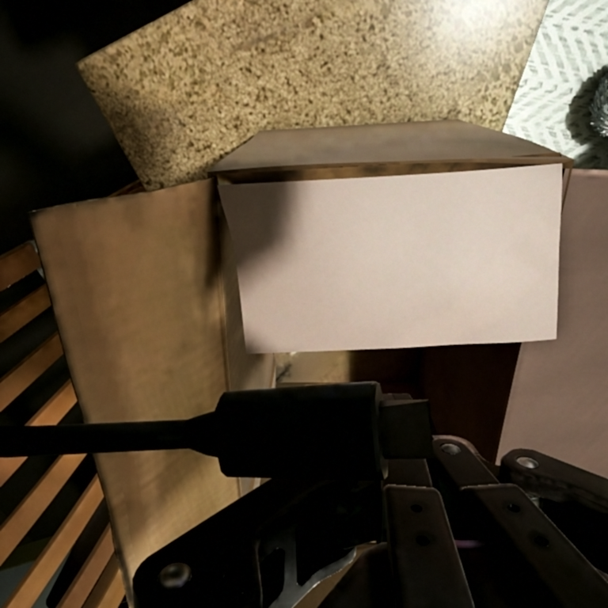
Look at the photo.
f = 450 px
Length of the straight line joining the wooden chair seen at <82, 510> and the point at <536, 122>? Roughly is fine. Spell it out. Sixty-seven centimetres.
depth from camera for the wooden chair seen at <82, 510>
Roughly is fine. Spell it out. Fifty-nine centimetres.
How much distance separates the camera from the point at <208, 382>? Roughly is fine. Spell it out. Twenty-three centimetres.
How much further away from here is the point at <536, 122> than the point at <127, 386>? Roughly is fine. Spell it out. Seventeen centimetres.
Need depth of the point at <545, 283> from the camera. Roughly is fine. Spell it out. Twenty centimetres.
The point at <184, 268> — depth? Roughly is fine. Spell it out. Twenty centimetres.
Give me the depth of the point at <516, 172>. Roughly is fine. Spell it out. Nineteen centimetres.
What depth does the camera see the point at <59, 188> at? Roughly is fine. Spell it out. One hundred twenty-five centimetres.
